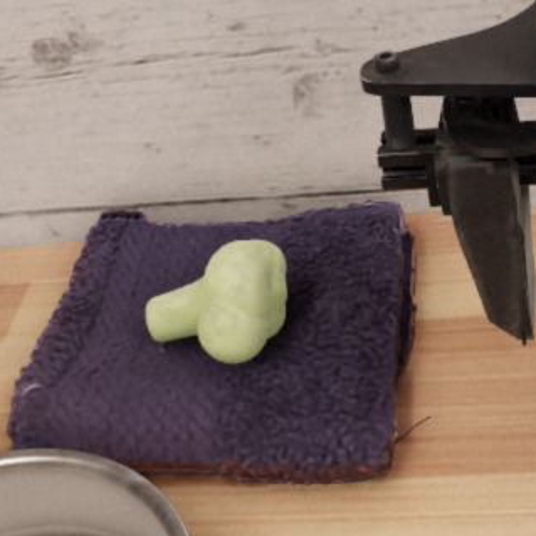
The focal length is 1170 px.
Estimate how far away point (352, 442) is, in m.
0.29
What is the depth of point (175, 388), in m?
0.32
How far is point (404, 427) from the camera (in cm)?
31.1
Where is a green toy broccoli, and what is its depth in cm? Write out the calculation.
Location: (236, 298)
Edges: (203, 275), (258, 350)
Apparent size = √((258 - 203)² + (350 - 275)²) = 93 px
Actual size ≈ 2.6 cm
Distance from the camera = focal length · actual size / apparent size = 1170 · 2.6 / 93 = 32.7 cm
